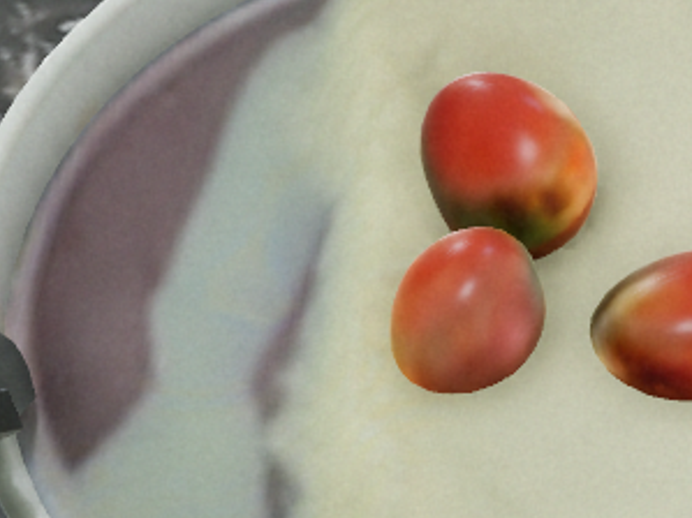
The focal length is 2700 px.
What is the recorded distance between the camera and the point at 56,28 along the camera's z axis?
1.726 m

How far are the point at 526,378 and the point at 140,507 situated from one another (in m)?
0.049

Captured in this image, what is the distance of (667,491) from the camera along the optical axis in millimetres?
313

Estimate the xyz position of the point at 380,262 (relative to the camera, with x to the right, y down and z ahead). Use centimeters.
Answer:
(0.4, 0.0, 33.6)

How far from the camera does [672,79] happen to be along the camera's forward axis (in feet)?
1.156

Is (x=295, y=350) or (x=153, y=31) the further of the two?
(x=153, y=31)

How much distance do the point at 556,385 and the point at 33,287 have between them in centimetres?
7.1

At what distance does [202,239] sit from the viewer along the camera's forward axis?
1.152 ft

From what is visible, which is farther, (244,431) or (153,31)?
(153,31)

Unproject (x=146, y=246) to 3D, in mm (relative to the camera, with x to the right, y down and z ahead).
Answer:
(-26, -2, 351)

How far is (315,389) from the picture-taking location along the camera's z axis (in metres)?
0.334

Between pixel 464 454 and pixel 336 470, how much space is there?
16mm

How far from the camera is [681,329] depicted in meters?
0.319

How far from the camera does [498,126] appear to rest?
0.336 metres

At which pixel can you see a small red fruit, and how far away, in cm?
[531,149], 33.3 cm

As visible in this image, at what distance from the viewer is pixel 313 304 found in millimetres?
343

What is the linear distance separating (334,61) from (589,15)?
3.5 cm
